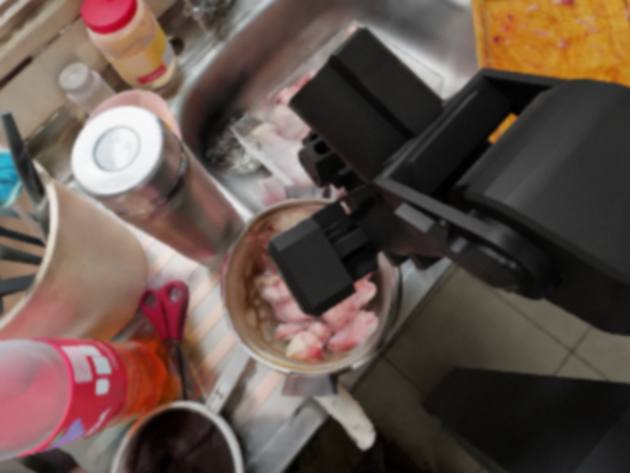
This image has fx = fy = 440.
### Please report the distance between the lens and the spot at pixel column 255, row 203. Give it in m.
0.672m

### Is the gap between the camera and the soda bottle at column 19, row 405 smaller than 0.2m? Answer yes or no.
No

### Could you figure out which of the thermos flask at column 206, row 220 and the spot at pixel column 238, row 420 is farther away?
The spot at pixel column 238, row 420

